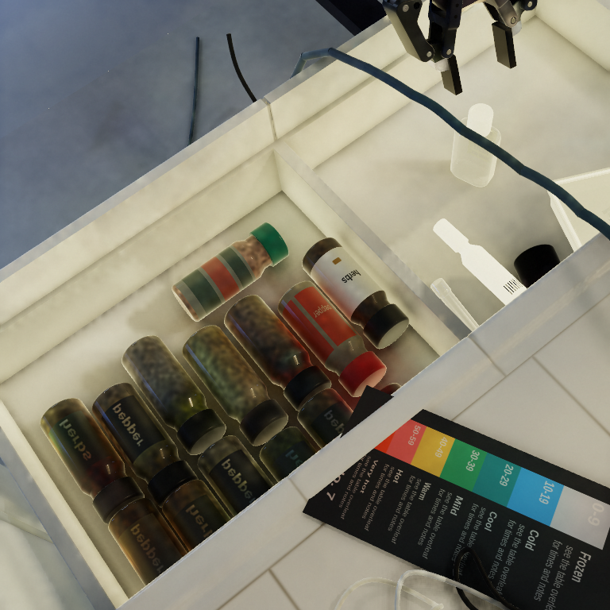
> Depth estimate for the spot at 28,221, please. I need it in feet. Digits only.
5.8
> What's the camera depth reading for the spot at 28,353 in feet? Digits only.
2.6
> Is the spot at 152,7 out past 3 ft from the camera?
yes
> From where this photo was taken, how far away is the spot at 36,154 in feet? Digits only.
6.1
